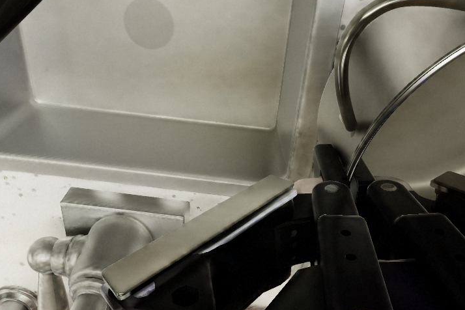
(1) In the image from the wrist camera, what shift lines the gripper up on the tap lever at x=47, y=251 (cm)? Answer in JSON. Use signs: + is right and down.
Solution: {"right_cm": -17.1, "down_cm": 9.8}
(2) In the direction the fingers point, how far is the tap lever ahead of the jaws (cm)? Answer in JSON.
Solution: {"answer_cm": 6.7}
